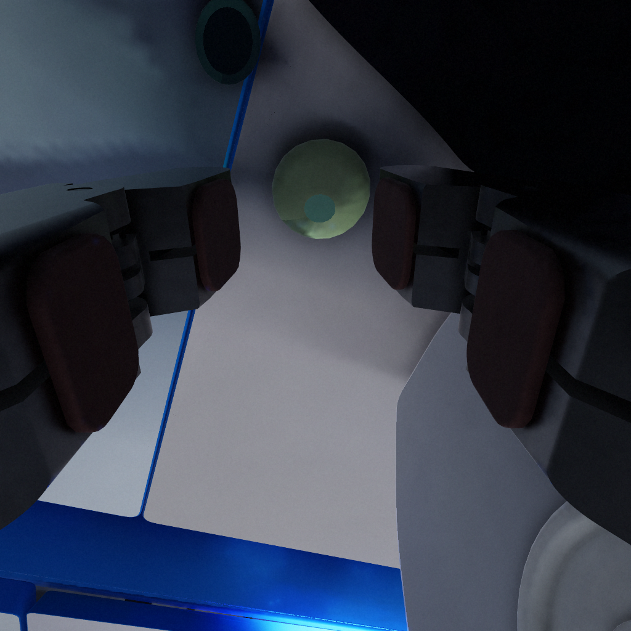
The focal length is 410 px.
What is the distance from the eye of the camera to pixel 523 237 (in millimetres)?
61

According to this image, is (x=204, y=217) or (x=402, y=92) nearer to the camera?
(x=204, y=217)

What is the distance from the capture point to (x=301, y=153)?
0.16 m

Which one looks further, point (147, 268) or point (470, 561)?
point (470, 561)

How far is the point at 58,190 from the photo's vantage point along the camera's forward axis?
0.09 metres

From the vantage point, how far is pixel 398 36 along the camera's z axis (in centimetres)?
13.4

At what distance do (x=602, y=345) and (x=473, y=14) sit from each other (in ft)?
0.41

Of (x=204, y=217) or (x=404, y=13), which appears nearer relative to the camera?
(x=204, y=217)

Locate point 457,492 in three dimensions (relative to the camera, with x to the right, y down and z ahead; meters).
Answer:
(0.056, 0.069, 0.161)

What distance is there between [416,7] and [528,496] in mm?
156

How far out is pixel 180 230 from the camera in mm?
104

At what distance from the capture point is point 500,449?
5.73 inches

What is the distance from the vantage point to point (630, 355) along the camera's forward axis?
0.05 metres

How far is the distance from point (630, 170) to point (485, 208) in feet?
0.32

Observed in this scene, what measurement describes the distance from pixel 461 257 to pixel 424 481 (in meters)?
0.12

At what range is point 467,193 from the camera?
0.10 metres

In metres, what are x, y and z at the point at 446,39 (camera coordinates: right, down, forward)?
(0.043, -0.090, 0.133)
